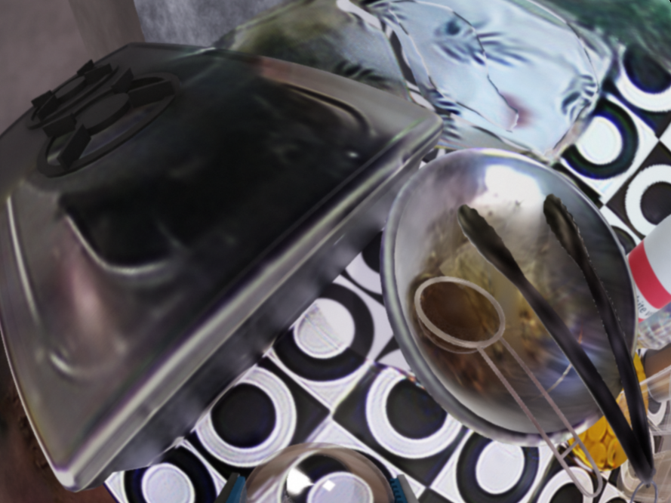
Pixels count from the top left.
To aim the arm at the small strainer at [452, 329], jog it 11.4 centimeters right and 6.3 centimeters up.
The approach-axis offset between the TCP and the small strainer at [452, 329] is 12.3 centimeters.
